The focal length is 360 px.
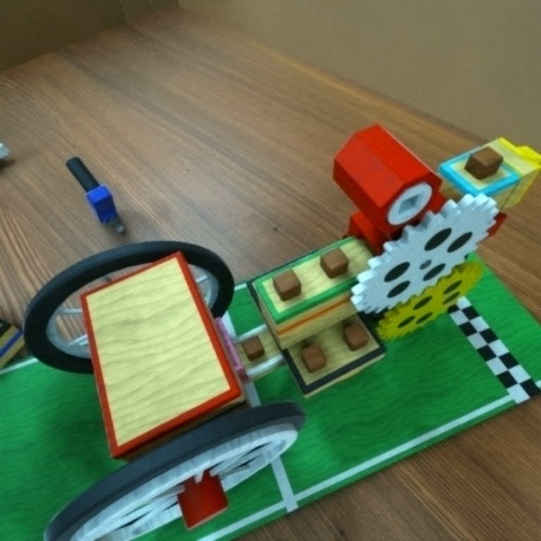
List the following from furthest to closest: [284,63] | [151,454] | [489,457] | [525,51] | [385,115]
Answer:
1. [284,63]
2. [385,115]
3. [525,51]
4. [489,457]
5. [151,454]

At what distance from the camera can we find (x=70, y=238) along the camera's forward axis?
420mm

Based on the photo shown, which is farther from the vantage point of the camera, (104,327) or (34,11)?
(34,11)

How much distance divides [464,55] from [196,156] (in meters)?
0.36

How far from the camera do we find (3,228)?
435 mm

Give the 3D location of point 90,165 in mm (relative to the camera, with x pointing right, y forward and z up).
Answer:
(-249, 494, 146)

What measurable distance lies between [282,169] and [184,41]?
1.371 ft

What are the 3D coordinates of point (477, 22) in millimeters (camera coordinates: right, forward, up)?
(237, 406, 283)

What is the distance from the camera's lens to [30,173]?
1.609 feet

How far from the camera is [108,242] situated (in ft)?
1.36

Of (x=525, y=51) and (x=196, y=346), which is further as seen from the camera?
(x=525, y=51)

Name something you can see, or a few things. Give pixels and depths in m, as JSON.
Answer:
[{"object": "studded wooden block", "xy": [336, 342], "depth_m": 0.243}, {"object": "big wheel", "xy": [198, 489], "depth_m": 0.193}, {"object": "rectangular block", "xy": [163, 313], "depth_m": 0.195}]

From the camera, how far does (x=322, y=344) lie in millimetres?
244

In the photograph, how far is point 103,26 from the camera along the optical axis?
726 millimetres

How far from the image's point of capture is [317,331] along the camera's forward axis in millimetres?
246

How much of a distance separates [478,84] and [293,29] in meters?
0.32

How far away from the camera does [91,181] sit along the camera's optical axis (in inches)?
14.47

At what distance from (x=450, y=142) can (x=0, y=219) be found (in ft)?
1.94
